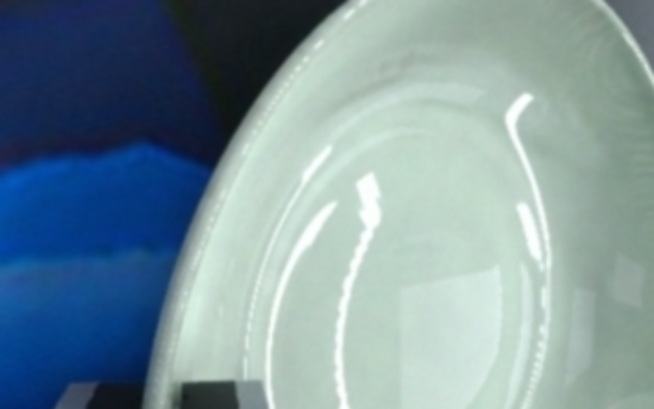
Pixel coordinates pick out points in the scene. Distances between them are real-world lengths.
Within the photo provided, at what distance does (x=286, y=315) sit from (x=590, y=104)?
0.403 feet

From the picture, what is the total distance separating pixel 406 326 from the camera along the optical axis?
143 mm

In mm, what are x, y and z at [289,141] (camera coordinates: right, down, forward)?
(-11, -15, 103)

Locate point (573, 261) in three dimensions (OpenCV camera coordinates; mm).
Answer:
(84, 19, 196)

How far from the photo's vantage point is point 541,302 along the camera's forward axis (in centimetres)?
19.2

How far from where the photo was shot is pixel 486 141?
0.163 m

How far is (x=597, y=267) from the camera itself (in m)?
0.197

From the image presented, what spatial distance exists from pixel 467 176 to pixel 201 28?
0.101m

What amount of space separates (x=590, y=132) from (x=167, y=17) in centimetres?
14.8

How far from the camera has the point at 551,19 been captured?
5.49 inches

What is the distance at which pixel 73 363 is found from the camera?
8.2cm

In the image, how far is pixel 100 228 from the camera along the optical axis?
8.3cm

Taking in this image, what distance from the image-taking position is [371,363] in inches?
5.29

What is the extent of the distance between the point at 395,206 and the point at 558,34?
0.068 metres

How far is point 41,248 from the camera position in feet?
0.248

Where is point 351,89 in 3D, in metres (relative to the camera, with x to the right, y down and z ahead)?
(0.003, -0.030, 0.115)
